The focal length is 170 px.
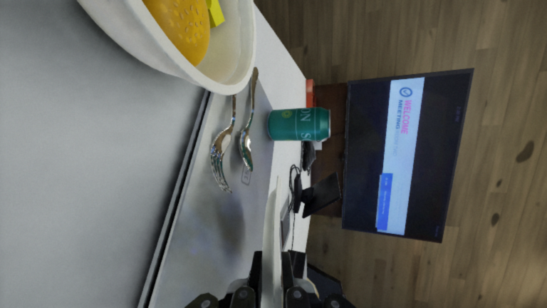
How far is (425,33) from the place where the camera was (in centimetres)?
134.6

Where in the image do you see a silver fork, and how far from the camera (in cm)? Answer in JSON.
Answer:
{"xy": [219, 141], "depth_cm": 18.3}

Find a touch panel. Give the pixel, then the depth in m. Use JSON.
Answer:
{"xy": [314, 202], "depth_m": 0.730}

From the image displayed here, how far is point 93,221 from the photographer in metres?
0.102

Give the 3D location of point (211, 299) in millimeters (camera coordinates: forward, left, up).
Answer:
(90, 32, -76)

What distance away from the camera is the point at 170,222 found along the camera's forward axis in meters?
0.139

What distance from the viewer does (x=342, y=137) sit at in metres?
1.427

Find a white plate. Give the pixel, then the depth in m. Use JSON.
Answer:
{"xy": [271, 239], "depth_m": 0.127}

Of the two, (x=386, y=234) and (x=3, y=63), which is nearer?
(x=3, y=63)

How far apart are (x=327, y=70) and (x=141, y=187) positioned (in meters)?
1.784

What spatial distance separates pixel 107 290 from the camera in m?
0.109

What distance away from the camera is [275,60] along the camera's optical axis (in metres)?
0.459

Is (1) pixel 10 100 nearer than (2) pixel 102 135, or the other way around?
(1) pixel 10 100

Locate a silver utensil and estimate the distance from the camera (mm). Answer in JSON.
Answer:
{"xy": [242, 144], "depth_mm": 240}

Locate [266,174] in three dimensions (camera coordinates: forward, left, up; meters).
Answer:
(0.344, 0.014, -0.041)

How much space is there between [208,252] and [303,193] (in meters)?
0.659

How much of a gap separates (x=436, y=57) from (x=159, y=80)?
1.980m

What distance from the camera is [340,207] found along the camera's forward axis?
5.128ft

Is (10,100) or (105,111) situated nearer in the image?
(10,100)

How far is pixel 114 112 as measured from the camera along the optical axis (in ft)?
0.366

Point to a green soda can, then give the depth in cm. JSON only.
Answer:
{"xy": [292, 129], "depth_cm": 32.4}

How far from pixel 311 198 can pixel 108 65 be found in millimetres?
746
